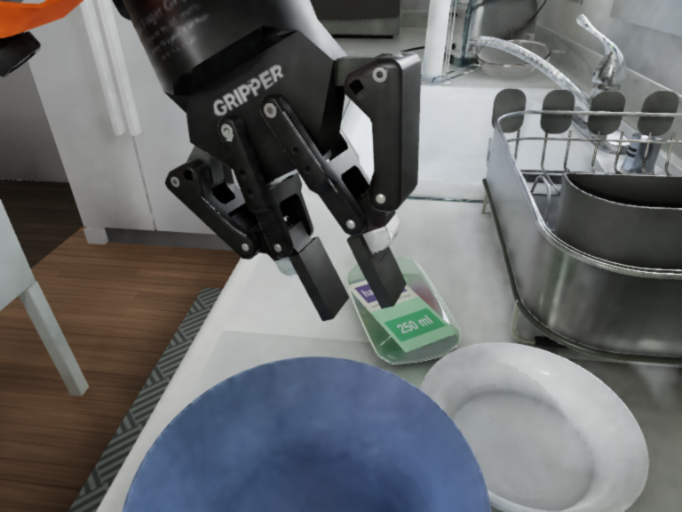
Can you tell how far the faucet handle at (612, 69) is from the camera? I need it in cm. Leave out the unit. 79.4
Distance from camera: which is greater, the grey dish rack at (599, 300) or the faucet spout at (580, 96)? faucet spout
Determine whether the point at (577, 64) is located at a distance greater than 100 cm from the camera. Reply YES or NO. YES
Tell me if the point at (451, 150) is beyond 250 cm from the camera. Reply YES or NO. NO
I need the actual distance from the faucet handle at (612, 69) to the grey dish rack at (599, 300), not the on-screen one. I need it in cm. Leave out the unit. 65.8
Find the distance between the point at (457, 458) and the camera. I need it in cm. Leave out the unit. 25.0
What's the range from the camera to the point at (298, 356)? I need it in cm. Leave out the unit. 38.9
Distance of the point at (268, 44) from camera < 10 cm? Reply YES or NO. NO
